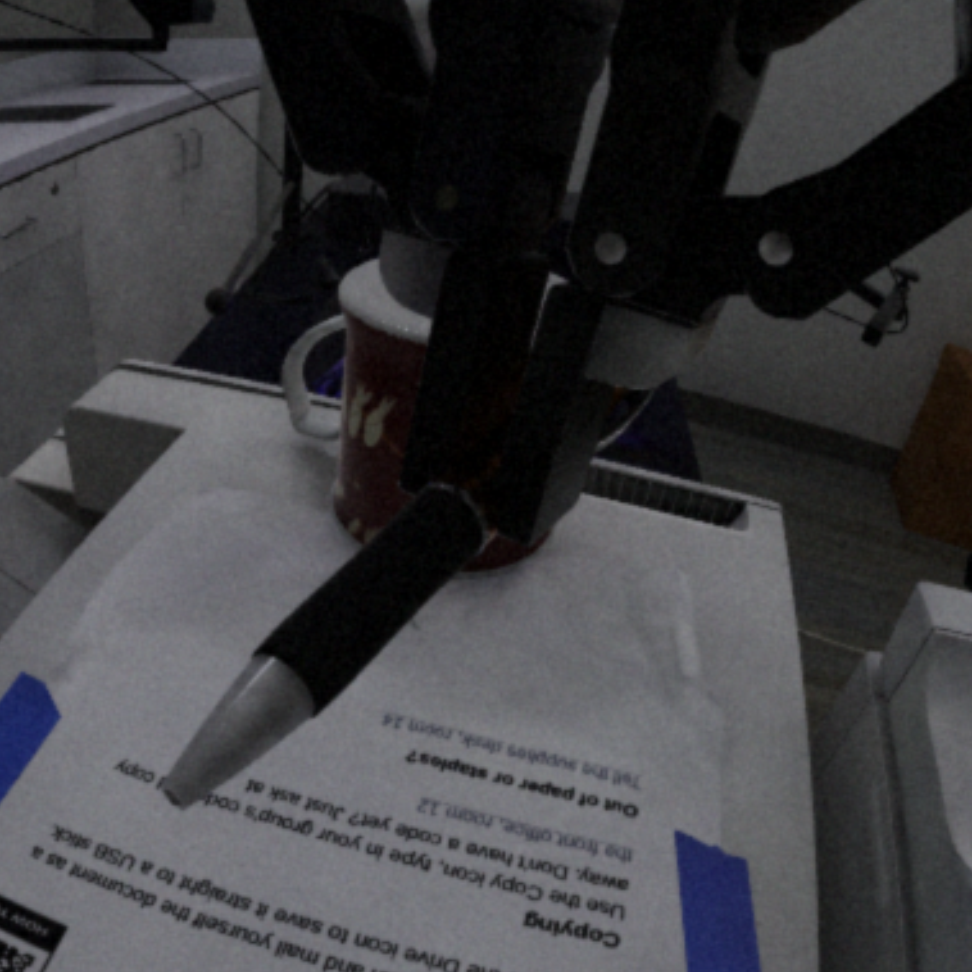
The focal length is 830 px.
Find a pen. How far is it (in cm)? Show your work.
Location: (403, 580)
Edges: (320, 587), (381, 648)
Span in the image = sqrt((381 - 320)^2 + (648 - 587)^2) = 86 px
Physical span ≈ 1.0 cm
Depth = focal length * physical span / span in the image = 830 * 1.0 / 86 = 9.7 cm
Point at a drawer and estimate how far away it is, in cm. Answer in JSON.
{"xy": [34, 216], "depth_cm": 135.3}
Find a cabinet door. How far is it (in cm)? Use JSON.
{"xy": [114, 247], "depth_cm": 165.8}
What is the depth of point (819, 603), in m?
1.888
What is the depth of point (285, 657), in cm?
8.7
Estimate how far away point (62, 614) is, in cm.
26.6
